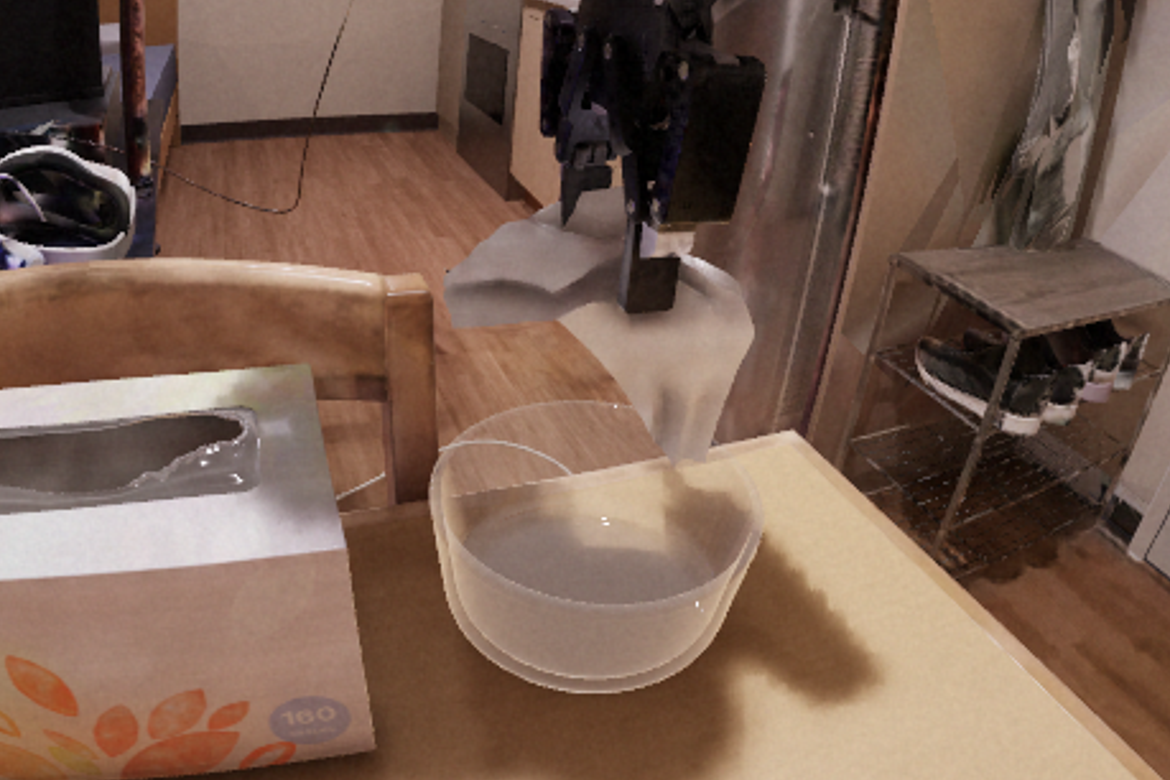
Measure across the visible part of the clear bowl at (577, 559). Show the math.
True span ≈ 13.9 cm
Edge pixels: (431, 483), (728, 604)
Span in the image = sqrt((728 - 431)^2 + (604 - 483)^2) = 321 px
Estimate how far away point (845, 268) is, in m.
1.472
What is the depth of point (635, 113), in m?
0.292
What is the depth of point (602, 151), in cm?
35.6
